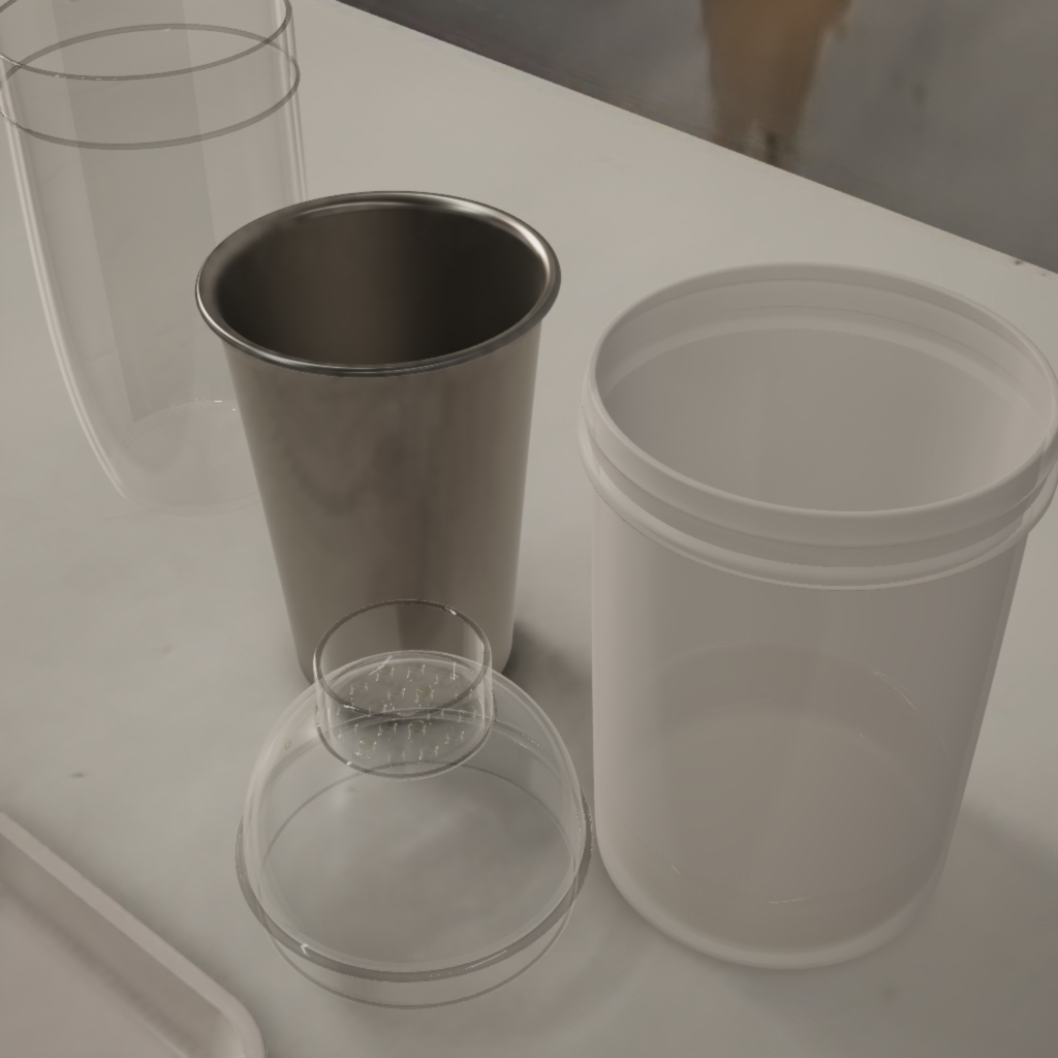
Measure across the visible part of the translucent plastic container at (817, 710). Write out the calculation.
Actual size ≈ 16.4 cm
Endpoints: (817, 262), (817, 968)
Size in the image = 968 - 262 = 706 px
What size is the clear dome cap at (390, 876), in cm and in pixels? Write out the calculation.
Actual size ≈ 8.4 cm
Endpoints: (327, 991), (502, 675)
Size in the image = sqrt((502 - 327)^2 + (991 - 675)^2) = 361 px
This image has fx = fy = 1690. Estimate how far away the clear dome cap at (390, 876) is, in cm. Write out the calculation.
Depth = focal length * actual size / size in the image = 1690 * 8.4 / 361 = 39.3 cm
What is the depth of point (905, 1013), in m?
0.393
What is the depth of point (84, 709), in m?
0.475
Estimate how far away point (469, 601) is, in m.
0.447
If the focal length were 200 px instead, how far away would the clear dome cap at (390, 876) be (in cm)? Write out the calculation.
Depth = focal length * actual size / size in the image = 200 * 8.4 / 361 = 4.7 cm
